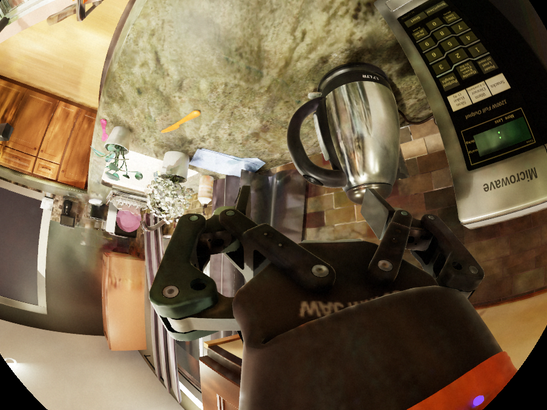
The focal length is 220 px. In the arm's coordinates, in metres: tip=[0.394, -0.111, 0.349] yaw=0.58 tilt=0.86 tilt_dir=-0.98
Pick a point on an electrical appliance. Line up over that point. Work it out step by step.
Electrical appliance: at (333, 72)
Going straight down, the gripper lands at: (291, 12)
Offset right in the image ≈ 0.090 m
Offset up in the image ≈ -0.113 m
Image right, in the arm's axes = (cos(yaw), sin(yaw)) = (cos(0.58), sin(0.58)) = (0.836, 0.548)
Image up, in the arm's axes = (-sin(yaw), cos(yaw)) = (-0.548, 0.836)
Move = offset right · image right + offset up · image up = 0.090 · (0.836, 0.548) + (-0.113) · (-0.548, 0.836) = (0.137, -0.045) m
New position = tip + move = (0.394, -0.111) + (0.137, -0.045) = (0.531, -0.156) m
Length of the move = √(0.137² + (-0.045)²) = 0.144 m
Lined up before moving (within 0.02 m)? 0.144 ≥ 0.02, so no
